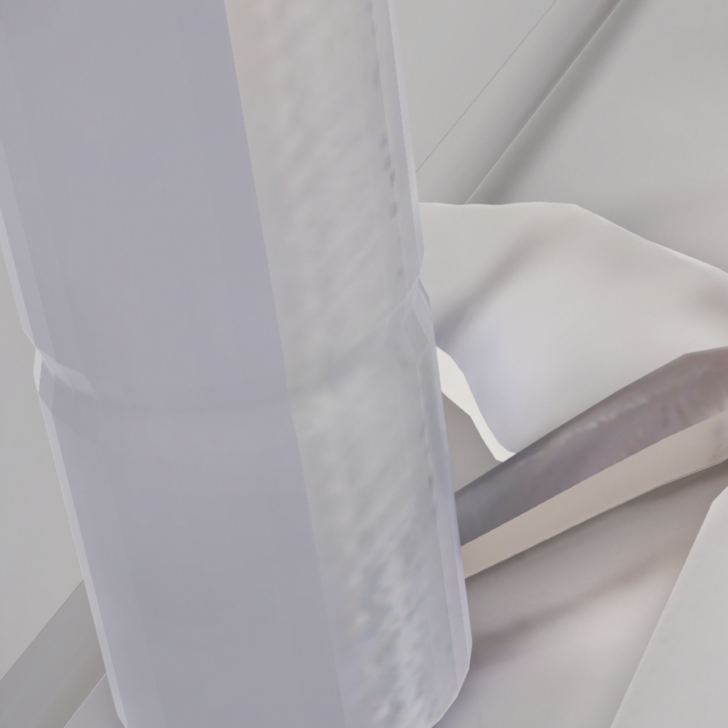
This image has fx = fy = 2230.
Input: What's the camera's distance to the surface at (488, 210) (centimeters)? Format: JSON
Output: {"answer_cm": 46.1}
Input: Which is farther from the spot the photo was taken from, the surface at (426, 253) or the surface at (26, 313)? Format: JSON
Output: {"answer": "surface at (426, 253)"}
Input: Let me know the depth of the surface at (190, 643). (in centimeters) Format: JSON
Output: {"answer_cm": 35.0}
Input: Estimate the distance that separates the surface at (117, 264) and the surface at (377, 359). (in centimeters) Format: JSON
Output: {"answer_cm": 4.5}
